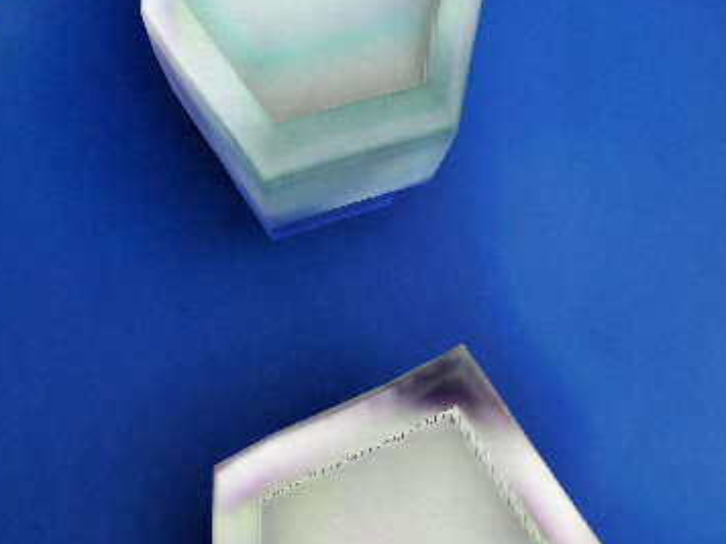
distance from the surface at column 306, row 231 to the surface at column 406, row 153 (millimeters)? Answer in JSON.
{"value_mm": 46}
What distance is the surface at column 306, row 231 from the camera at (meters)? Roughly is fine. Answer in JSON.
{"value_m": 0.18}
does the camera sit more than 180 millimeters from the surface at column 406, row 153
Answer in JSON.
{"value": false}
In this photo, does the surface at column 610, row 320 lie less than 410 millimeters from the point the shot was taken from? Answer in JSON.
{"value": true}
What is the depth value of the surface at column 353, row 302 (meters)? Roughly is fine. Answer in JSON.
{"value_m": 0.18}
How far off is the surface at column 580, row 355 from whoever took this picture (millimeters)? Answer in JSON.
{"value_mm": 176}
